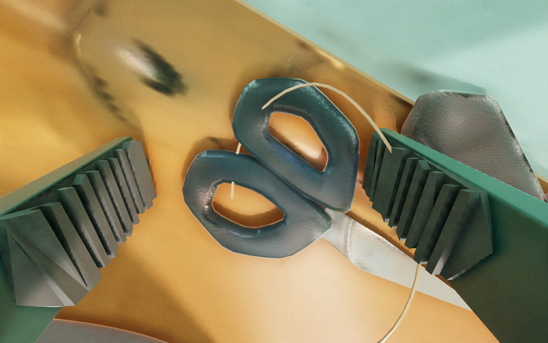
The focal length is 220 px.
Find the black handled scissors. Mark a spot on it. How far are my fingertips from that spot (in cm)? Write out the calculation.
Where the fingertips would meet: at (258, 164), depth ≈ 8.2 cm
Black handled scissors: at (265, 176), depth ≈ 8.0 cm
Ahead = object depth − fingertip depth = 8.0 − 8.2 = -0.2 cm
Right of the fingertips ≈ 0.2 cm
Down from the fingertips ≈ 0.4 cm
Straight-line distance = √(ahead² + right² + down²) = √((-0.2)² + 0.2² + 0.4²) = 0.5 cm
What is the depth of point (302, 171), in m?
0.080
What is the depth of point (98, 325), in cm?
9.0
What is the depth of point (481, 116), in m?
0.076
